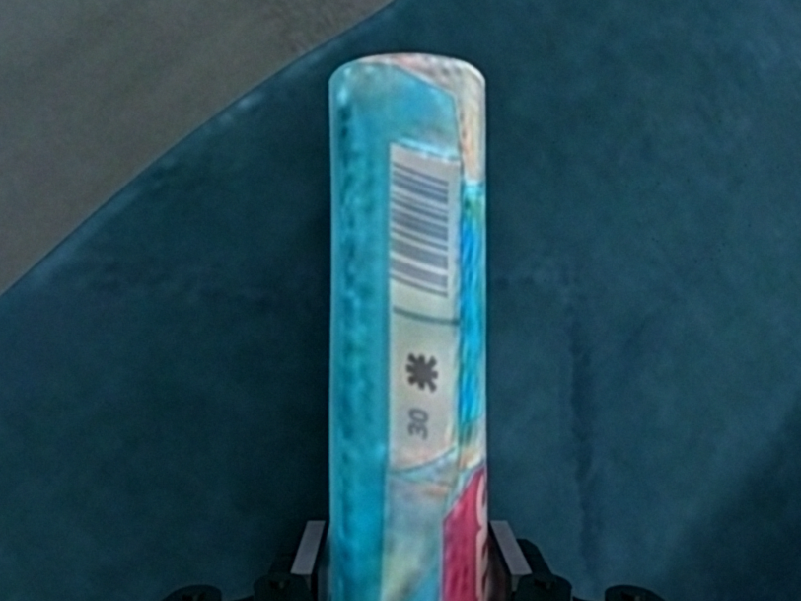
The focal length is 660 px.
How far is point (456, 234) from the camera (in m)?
0.17
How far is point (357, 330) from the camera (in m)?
0.17
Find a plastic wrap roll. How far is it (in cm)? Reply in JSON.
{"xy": [383, 445], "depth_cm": 16.9}
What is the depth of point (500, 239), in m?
0.25
